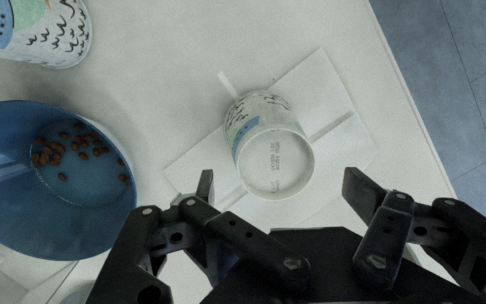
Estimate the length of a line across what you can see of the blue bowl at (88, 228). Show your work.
Real size ≈ 16.4 cm
Edge pixels: (68, 111), (68, 260)
Apparent size = 260 - 111 = 149 px
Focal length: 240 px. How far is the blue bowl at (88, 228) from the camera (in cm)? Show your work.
Distance from the camera = focal length · real size / apparent size = 240 · 16.4 / 149 = 26.4 cm
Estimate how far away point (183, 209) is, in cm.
10.8
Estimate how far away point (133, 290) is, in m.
0.07
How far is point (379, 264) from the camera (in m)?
0.07
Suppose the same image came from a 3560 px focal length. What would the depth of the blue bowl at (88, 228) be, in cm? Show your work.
Distance from the camera = focal length · real size / apparent size = 3560 · 16.4 / 149 = 391.8 cm
